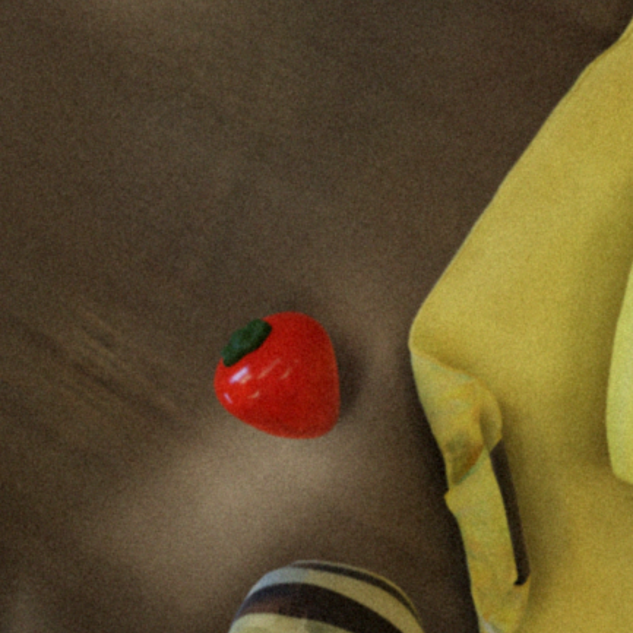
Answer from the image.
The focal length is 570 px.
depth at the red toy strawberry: 6.8 inches
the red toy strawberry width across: 1.5 inches
